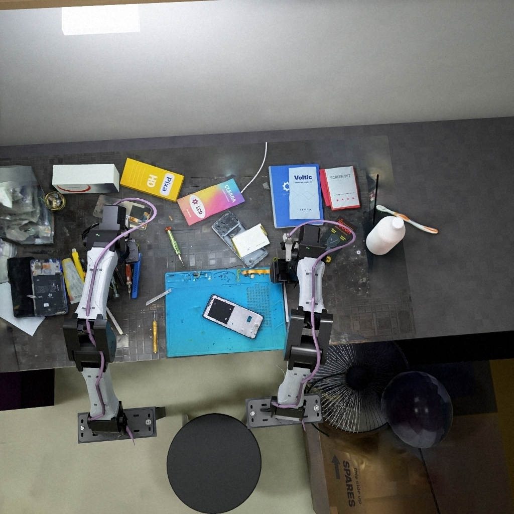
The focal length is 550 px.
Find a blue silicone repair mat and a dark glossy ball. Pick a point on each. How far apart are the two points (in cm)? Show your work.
Blue silicone repair mat: pixel (195, 328), depth ≈ 155.4 cm
Dark glossy ball: pixel (419, 416), depth ≈ 161.0 cm
Offset across the image ≈ 70.7 cm
Depth offset = 161.0 - 155.4 = 5.6 cm
Total distance = sqrt(offset across the image^2 + depth offset^2) = sqrt(70.7^2 + 5.6^2) = 70.9 cm
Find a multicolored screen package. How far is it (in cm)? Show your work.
Pixel: (210, 198)
Opposite edges: (182, 213), (238, 188)
Size in the image = sqrt((238 - 182)^2 + (213 - 188)^2) = 61 px
Physical size ≈ 18.4 cm
Depth = focal length * physical size / size in the image = 550 * 18.4 / 61 = 165.9 cm
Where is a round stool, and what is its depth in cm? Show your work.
Pixel: (217, 463)
Opposite edges: (166, 466), (261, 459)
Size in the image = sqrt((261 - 166)^2 + (466 - 459)^2) = 95 px
Physical size ≈ 31.7 cm
Depth = focal length * physical size / size in the image = 550 * 31.7 / 95 = 183.5 cm
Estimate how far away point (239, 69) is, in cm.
139.9
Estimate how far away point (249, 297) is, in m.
1.579
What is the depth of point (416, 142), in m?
1.714
